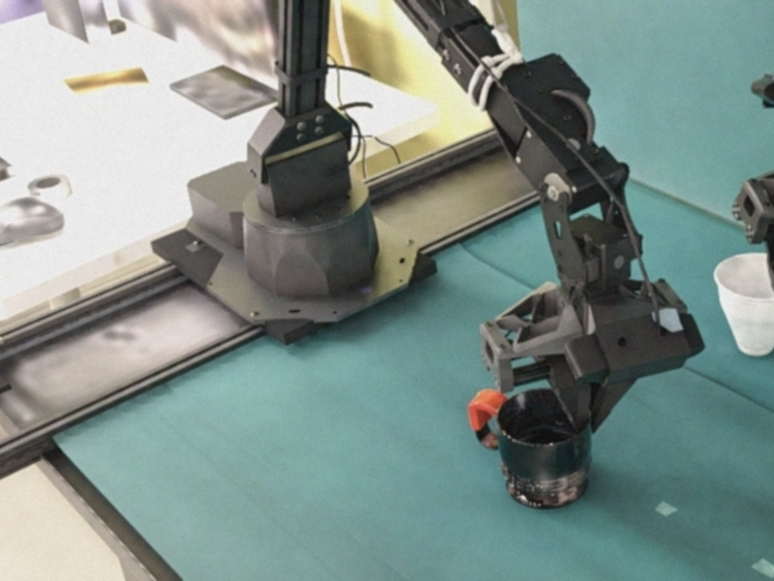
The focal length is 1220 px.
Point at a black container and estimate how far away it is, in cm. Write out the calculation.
Position in the image: (543, 470)
Edge pixels: (528, 389), (532, 508)
Span in the image = √((532 − 528)² + (508 − 389)²) = 119 px
True span ≈ 9.3 cm
Distance = focal length × true span / span in the image = 1220 × 9.3 / 119 = 95.3 cm
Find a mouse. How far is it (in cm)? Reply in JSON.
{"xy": [40, 214], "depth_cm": 144.6}
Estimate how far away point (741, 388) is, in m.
1.07
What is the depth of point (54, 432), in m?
1.07
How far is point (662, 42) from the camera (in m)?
1.32
